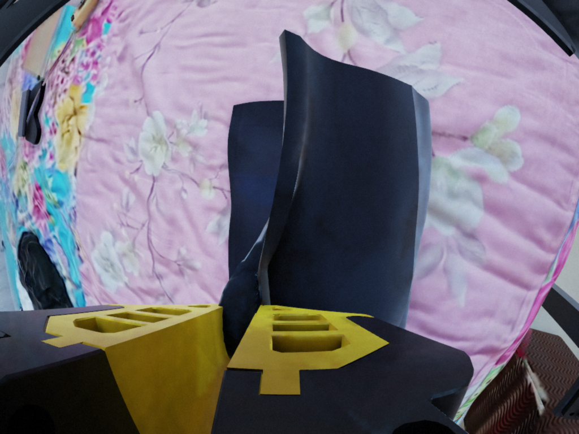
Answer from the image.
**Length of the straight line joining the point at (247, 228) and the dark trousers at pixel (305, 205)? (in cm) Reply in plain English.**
Straight-line distance, the point at (247, 228) to the dark trousers at pixel (305, 205): 22.7 centimetres.

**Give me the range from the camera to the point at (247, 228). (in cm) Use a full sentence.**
In camera coordinates, the point at (247, 228) has a depth of 31.1 centimetres.

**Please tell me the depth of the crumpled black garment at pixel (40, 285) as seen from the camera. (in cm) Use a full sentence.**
The crumpled black garment at pixel (40, 285) lies at roughly 57.2 centimetres from the camera.

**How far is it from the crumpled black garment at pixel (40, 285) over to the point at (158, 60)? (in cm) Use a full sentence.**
The crumpled black garment at pixel (40, 285) and the point at (158, 60) sit about 71.9 centimetres from each other.

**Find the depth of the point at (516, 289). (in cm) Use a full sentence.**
The distance between the lens and the point at (516, 289) is 21.9 centimetres.

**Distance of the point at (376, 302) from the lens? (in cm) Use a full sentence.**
The range from the camera to the point at (376, 302) is 12.5 centimetres.

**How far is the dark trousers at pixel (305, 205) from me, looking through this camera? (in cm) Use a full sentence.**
The camera is separated from the dark trousers at pixel (305, 205) by 9.0 centimetres.

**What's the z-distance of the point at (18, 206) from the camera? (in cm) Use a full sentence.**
Looking through the camera, the point at (18, 206) is about 66.8 centimetres away.

